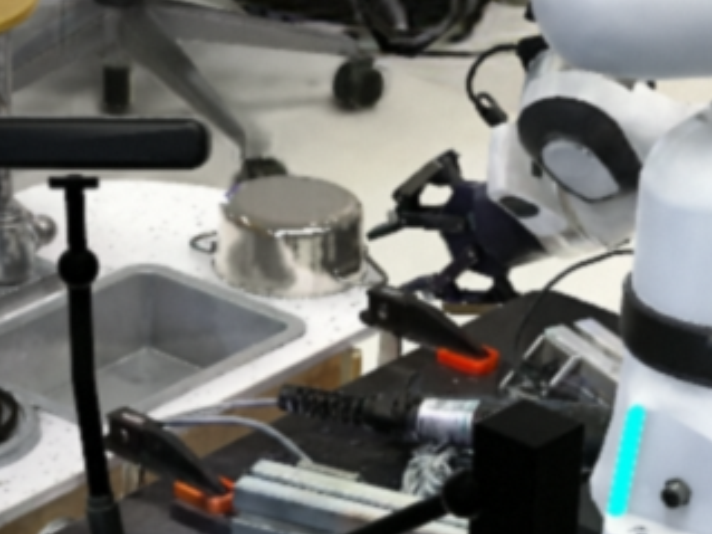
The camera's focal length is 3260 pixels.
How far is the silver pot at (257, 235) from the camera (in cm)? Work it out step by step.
Real span ~ 13.5 cm
Opposite edges: (208, 253), (363, 222)
Span in pixels = sqrt((363 - 208)**2 + (253 - 222)**2) = 158 px
Depth = focal length * real span / span in pixels = 3260 * 13.5 / 158 = 278.5 cm
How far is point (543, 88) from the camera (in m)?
2.44
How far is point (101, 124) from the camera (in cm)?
165.5
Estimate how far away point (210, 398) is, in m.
2.49
